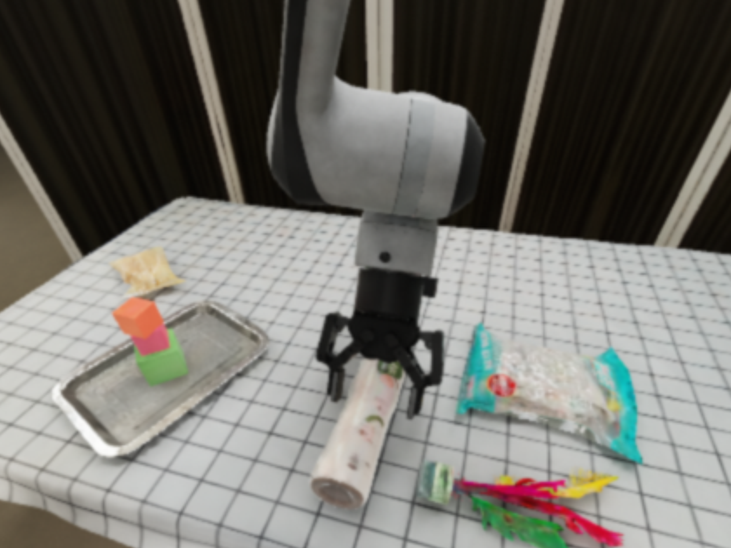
Please determine how far apart the colourful feather shuttlecock near (441, 479) and the steel tray near (98, 394) are.
Answer:
About 470 millimeters.
Please determine how far apart the green cube near (171, 359) and the white bottle near (375, 392) are.
Answer:
About 288 millimeters.
Please determine how far apart the spot at (636, 98) and the small orange cube near (143, 317) are.
Answer:
About 1221 millimeters.
Please determine how far apart the spot at (268, 503) and the spot at (723, 336) are.
Answer:
About 701 millimeters.
Please determine how far apart the spot at (154, 195) and the spot at (187, 242) are.
Answer:
About 531 millimeters.
Please determine how far apart the spot at (677, 477) and the spot at (289, 406) are.
Answer:
About 465 millimeters.
